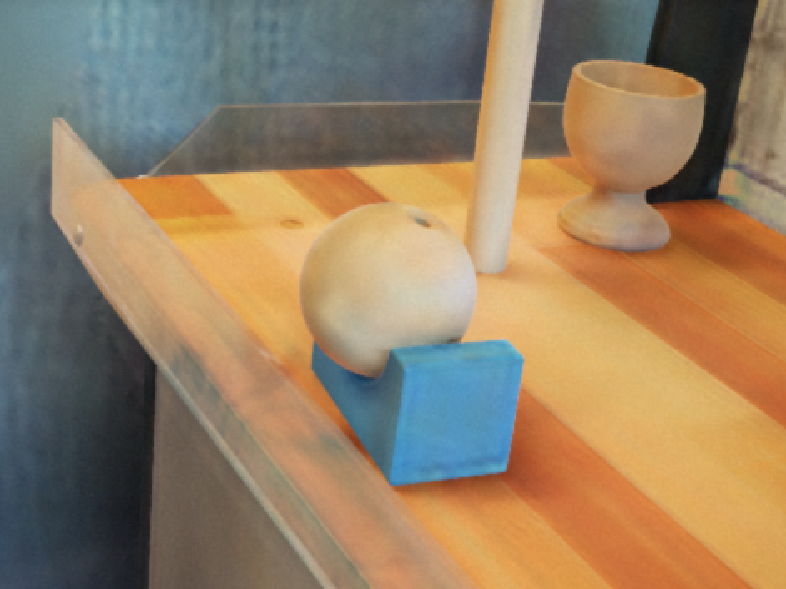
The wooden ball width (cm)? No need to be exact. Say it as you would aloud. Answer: Four centimetres.
